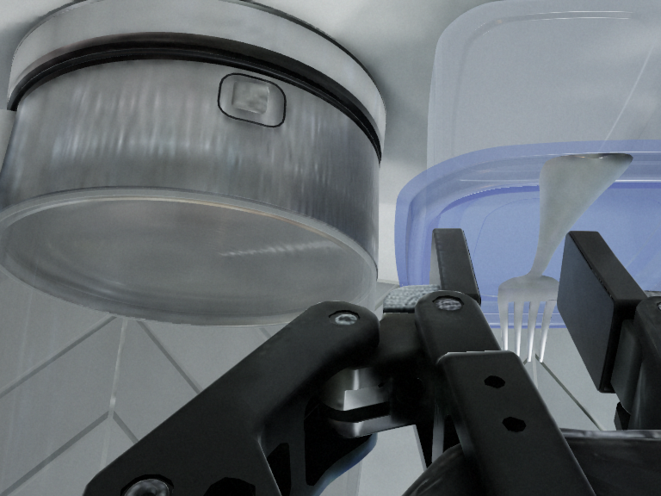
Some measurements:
The z-distance from the camera to the silver fork near (560,209) is 196 mm.
The range from the camera to the spot at (343,429) is 119 mm.
In this image, the depth of the spot at (489,461) is roughly 78 mm.
The estimated depth of the spot at (100,123) from the camera is 219 mm.
Judging by eye, the spot at (398,420) is 121 mm from the camera.
From where the picture was taken, the spot at (13,151) is about 239 mm away.
Seen from the camera, the spot at (435,391) lies at a depth of 104 mm.
Between the spot at (489,461) and the silver fork near (560,209), the distance is 132 mm.
